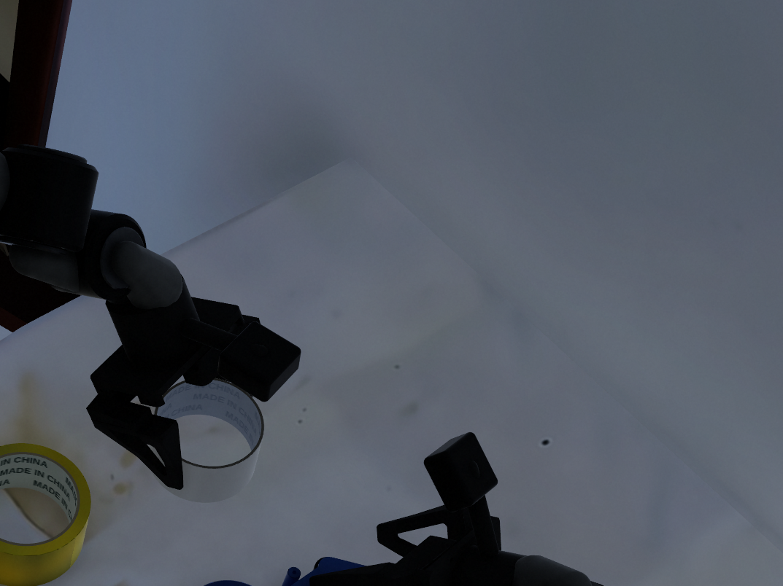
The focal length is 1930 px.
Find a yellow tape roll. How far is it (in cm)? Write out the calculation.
Pixel: (0, 556)
Endpoints: (7, 585), (35, 444)
Span in the image = √((35 - 7)² + (585 - 444)²) = 144 px
Physical span ≈ 10.5 cm
Depth = focal length · physical span / span in the image = 1930 · 10.5 / 144 = 140.7 cm
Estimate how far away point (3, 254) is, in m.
2.213
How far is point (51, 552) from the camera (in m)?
1.374
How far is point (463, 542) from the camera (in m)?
1.343
